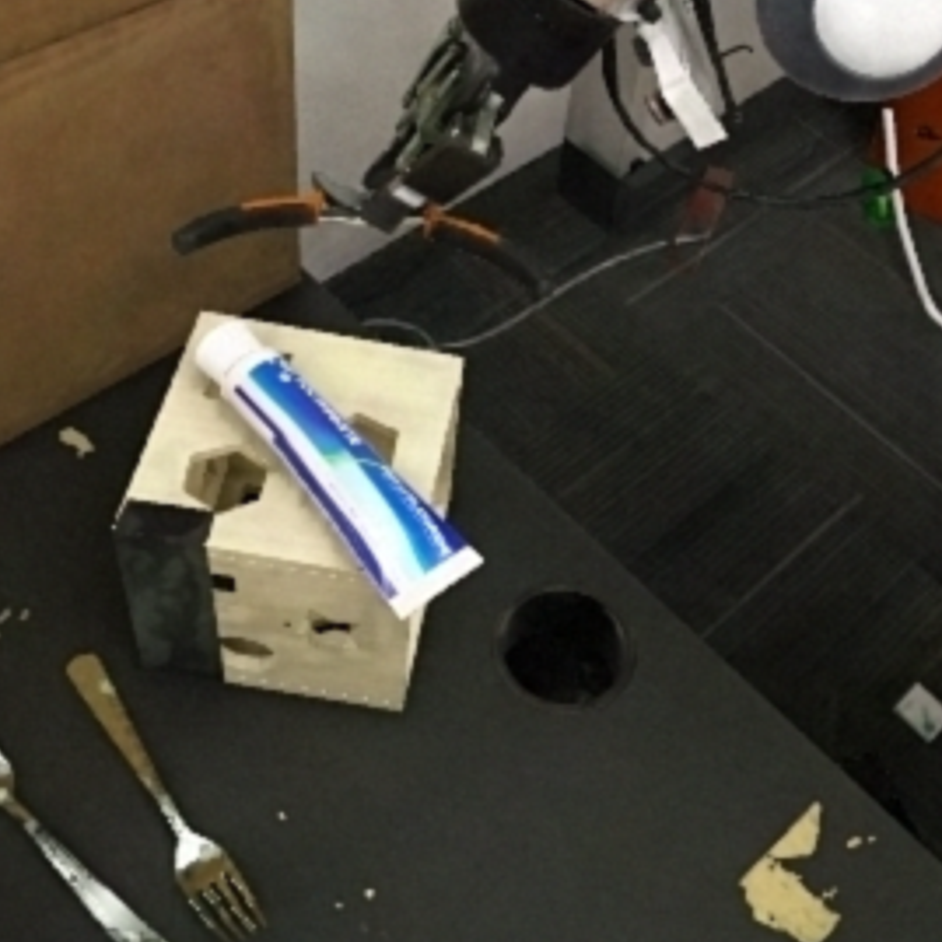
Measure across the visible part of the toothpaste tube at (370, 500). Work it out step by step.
True size ≈ 15.1 cm
Opposite edges: (252, 351), (443, 591)
Size in the image = √((443 - 252)² + (591 - 351)²) = 307 px
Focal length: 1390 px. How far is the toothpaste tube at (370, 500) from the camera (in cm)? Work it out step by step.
Depth = focal length × true size / size in the image = 1390 × 15.1 / 307 = 68.4 cm
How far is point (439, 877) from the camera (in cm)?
70.2
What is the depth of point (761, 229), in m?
2.118
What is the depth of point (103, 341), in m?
0.834
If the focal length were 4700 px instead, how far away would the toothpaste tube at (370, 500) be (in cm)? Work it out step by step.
Depth = focal length × true size / size in the image = 4700 × 15.1 / 307 = 231.2 cm
